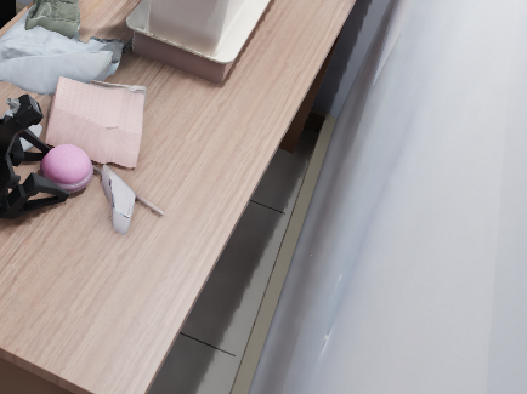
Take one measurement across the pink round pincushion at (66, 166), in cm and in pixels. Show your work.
True size: about 6.5 cm
Edge pixels: (46, 154), (90, 180)
Size in pixels = sqrt((90 - 46)^2 + (180 - 154)^2) = 51 px
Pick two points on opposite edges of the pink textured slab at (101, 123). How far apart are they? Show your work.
True size: about 12.7 cm
Edge pixels: (50, 113), (141, 131)
Size in pixels = sqrt((141 - 50)^2 + (131 - 113)^2) = 93 px
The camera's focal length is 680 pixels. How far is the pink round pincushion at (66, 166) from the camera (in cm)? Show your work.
Distance from the camera = focal length * true size / size in pixels = 680 * 6.5 / 51 = 86.7 cm
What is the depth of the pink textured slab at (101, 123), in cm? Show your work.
Distance from the camera = focal length * true size / size in pixels = 680 * 12.7 / 93 = 92.9 cm
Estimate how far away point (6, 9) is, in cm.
141.0
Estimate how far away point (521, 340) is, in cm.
26.0
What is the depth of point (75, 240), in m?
0.830
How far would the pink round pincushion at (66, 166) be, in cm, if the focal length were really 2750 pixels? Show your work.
Distance from the camera = focal length * true size / size in pixels = 2750 * 6.5 / 51 = 350.5 cm
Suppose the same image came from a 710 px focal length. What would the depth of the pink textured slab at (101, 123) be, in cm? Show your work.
Distance from the camera = focal length * true size / size in pixels = 710 * 12.7 / 93 = 97.0 cm
